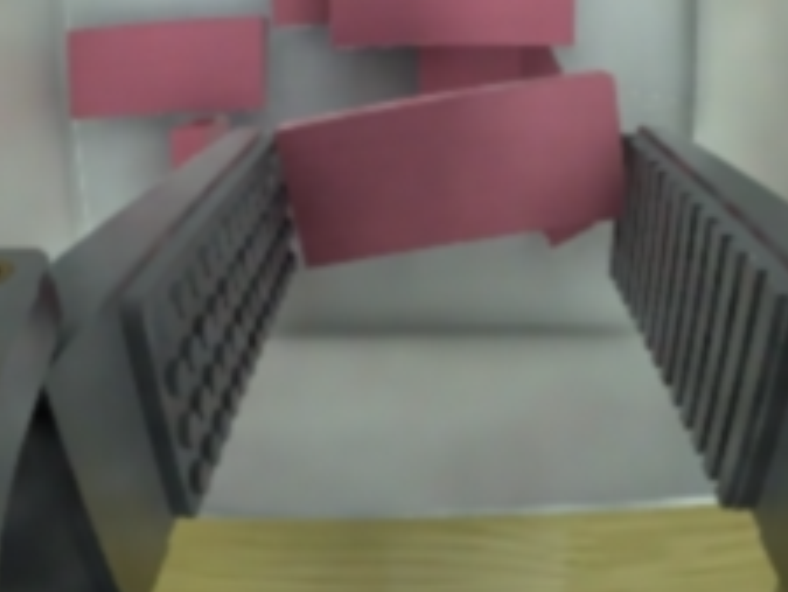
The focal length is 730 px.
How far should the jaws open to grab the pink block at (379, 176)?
2.1 cm

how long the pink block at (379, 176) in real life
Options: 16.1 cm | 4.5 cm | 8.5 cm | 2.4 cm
4.5 cm

